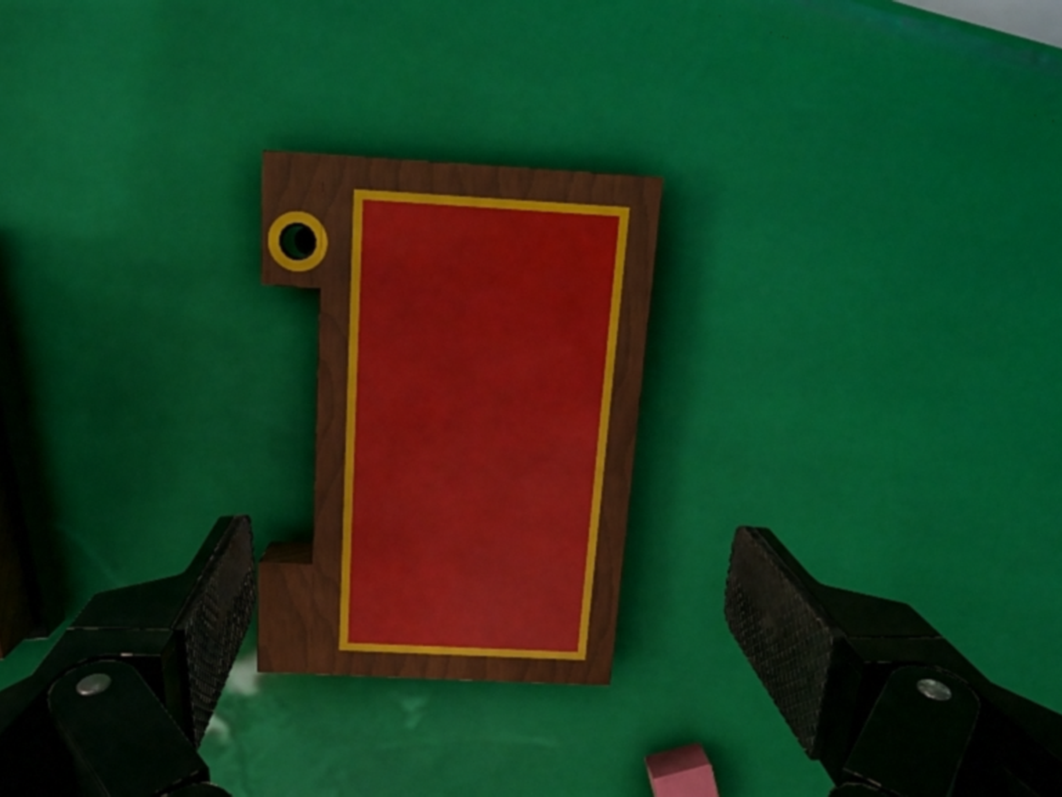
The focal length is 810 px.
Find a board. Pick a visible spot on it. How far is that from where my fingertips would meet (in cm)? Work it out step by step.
Where the fingertips would meet: pixel (491, 529), depth ≈ 16.4 cm
Board: pixel (523, 406), depth ≈ 18.8 cm
Ahead = object depth − fingertip depth = 18.8 − 16.4 = 2.4 cm
Right of the fingertips ≈ 0.8 cm
Down from the fingertips ≈ -2.5 cm
Straight-line distance = √(ahead² + right² + down²) = √(2.4² + 0.8² + (-2.5)²) = 3.6 cm
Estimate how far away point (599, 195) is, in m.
0.18
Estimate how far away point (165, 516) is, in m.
0.20
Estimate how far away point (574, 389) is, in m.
0.19
